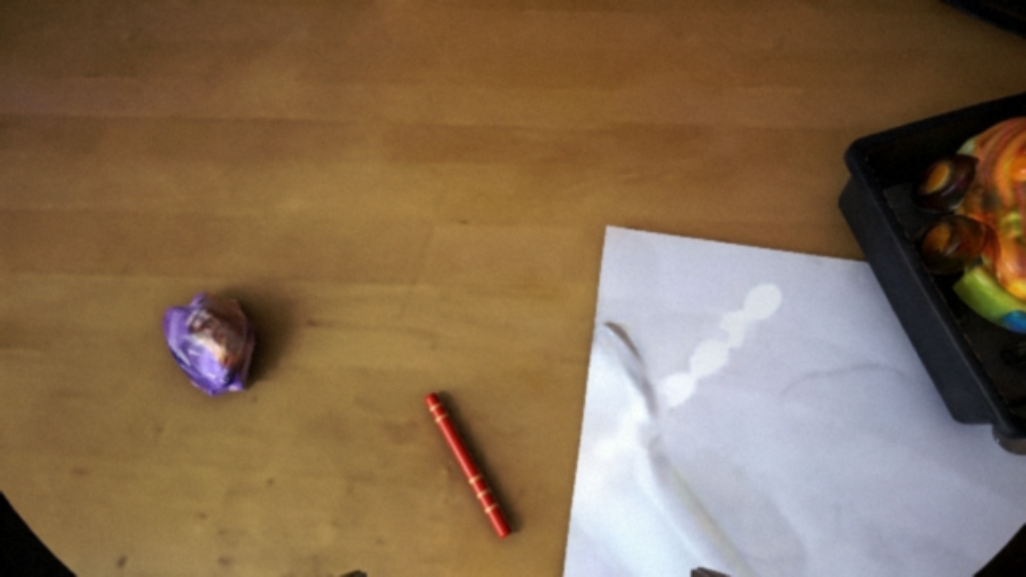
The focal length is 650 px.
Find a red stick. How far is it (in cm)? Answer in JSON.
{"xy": [472, 467], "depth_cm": 34.5}
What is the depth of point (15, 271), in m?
0.393
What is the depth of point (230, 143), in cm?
42.2
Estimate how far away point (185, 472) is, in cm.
35.2
